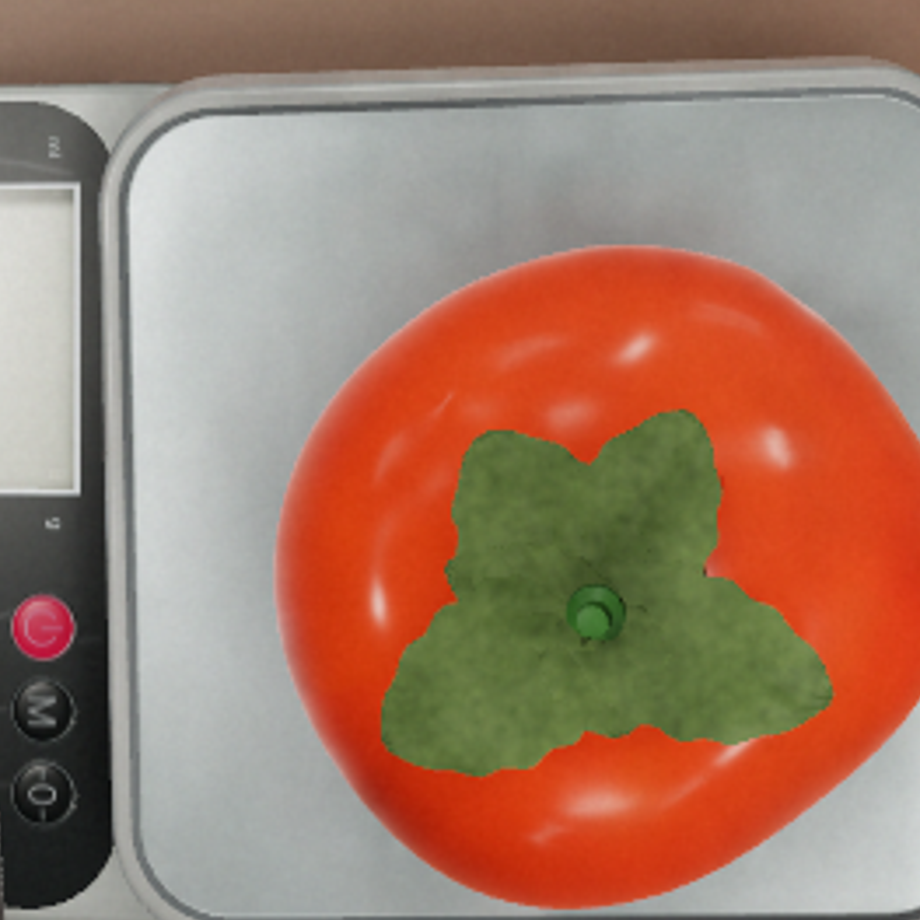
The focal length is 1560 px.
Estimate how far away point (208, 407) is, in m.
0.26
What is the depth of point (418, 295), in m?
0.25
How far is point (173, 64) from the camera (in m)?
0.29
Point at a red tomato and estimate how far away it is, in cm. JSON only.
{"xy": [533, 578], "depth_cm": 19.0}
